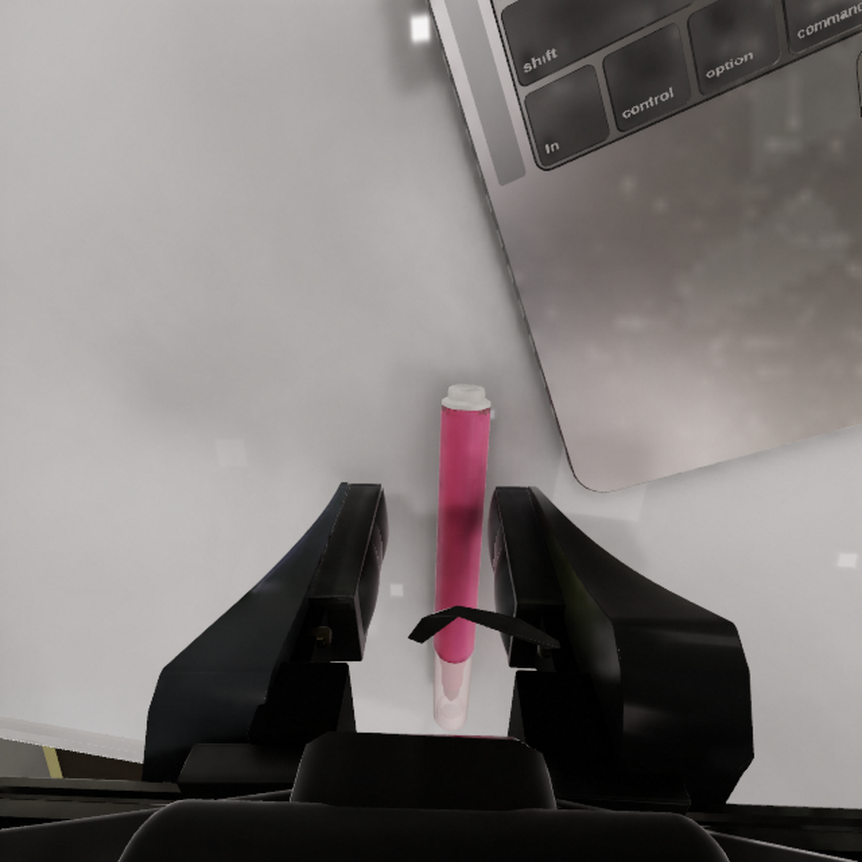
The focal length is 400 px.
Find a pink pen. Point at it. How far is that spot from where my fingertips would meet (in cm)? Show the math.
Where the fingertips would meet: pixel (438, 513), depth ≈ 12.3 cm
Pink pen: pixel (459, 466), depth ≈ 12.0 cm
Forward = object depth - fingertip depth = 12.0 - 12.3 = -0.3 cm
Right of the fingertips ≈ 0.6 cm
Down from the fingertips ≈ -1.4 cm
Straight-line distance = √(forward² + right² + down²) = √((-0.3)² + 0.6² + (-1.4)²) = 1.6 cm
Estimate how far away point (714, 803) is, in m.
0.057
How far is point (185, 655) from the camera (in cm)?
6.7
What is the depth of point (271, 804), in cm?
2.8
